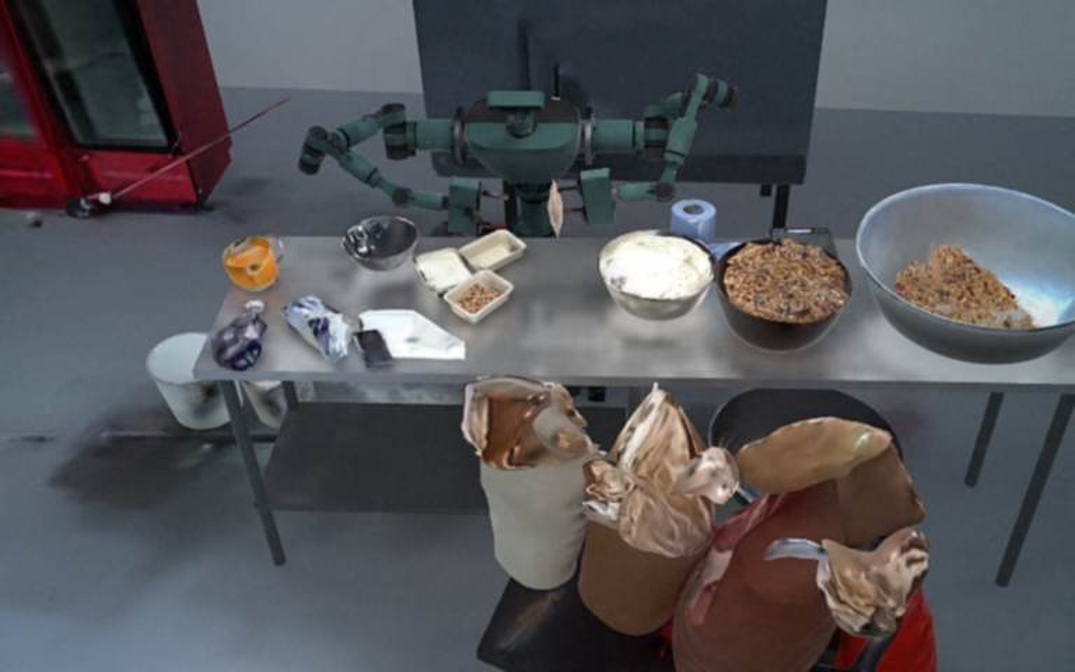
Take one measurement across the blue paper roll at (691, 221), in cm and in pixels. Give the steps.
True span ≈ 12.4 cm
Edge pixels: (670, 221), (715, 221)
Span in pixels = 715 - 670 = 45 px
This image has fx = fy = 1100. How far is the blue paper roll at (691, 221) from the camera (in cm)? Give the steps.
Distance = focal length · true span / span in pixels = 1100 · 12.4 / 45 = 303.1 cm
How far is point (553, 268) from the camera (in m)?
3.188
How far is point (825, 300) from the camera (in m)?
2.706
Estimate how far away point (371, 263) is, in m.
3.127
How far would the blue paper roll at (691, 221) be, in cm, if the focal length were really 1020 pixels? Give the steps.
Distance = focal length · true span / span in pixels = 1020 · 12.4 / 45 = 281.1 cm
